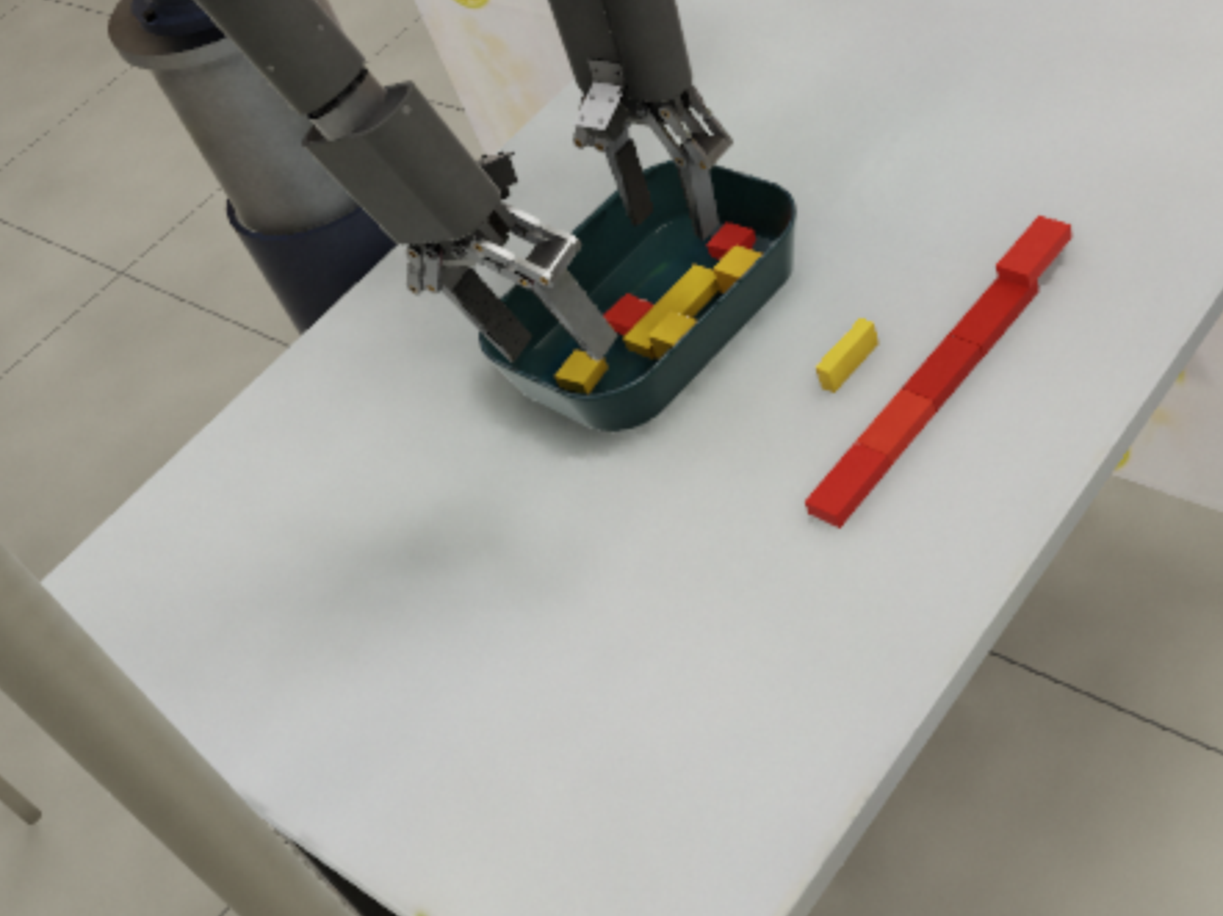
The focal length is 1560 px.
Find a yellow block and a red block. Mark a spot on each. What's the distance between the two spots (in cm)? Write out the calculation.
Yellow block: pixel (834, 361), depth ≈ 110.2 cm
Red block: pixel (861, 471), depth ≈ 103.7 cm
Gap in the image plane ≈ 7.7 cm
Depth gap = 110.2 − 103.7 = 6.5 cm
Distance = √(gap in the image plane² + depth gap²) = √(7.7² + 6.5²) = 10.1 cm
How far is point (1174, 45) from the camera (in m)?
1.279
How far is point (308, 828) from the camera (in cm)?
97.8
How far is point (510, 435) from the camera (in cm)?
117.3
